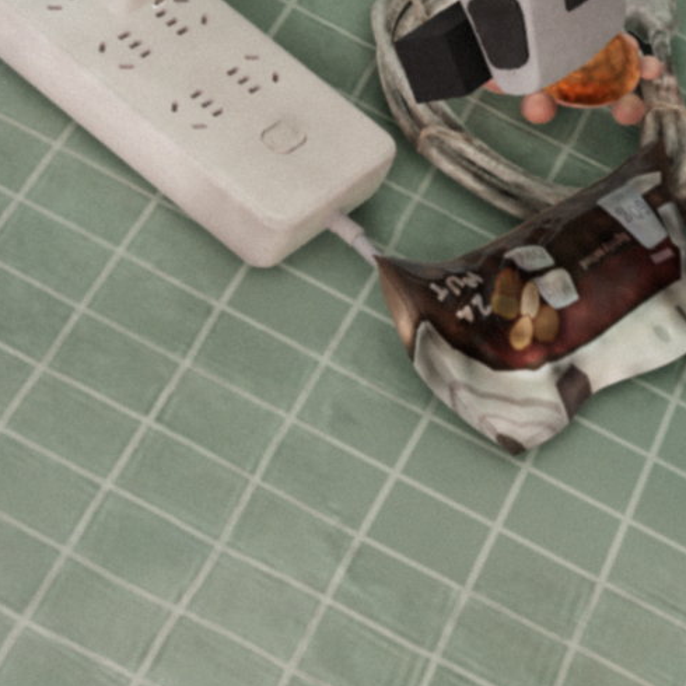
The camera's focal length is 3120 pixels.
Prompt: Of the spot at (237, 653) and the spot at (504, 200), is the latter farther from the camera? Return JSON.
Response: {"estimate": true}

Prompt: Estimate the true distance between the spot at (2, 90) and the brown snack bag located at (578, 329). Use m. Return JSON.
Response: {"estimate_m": 0.3}

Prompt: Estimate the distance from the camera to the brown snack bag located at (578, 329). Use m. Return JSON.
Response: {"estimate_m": 1.3}

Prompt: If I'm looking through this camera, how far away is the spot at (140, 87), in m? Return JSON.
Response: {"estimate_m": 1.3}

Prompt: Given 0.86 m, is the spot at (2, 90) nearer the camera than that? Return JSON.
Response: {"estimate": false}

